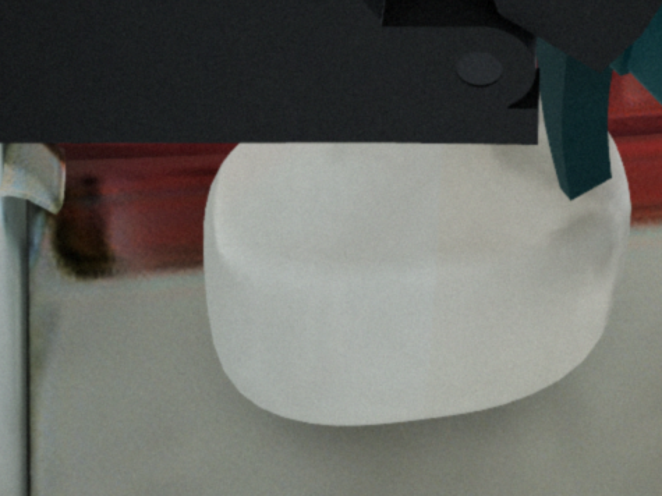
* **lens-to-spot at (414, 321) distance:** 33.5 centimeters
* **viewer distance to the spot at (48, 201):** 41.7 centimeters
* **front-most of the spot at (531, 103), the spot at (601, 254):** the spot at (531, 103)
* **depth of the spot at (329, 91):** 12.5 centimeters
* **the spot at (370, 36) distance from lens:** 12.0 centimeters
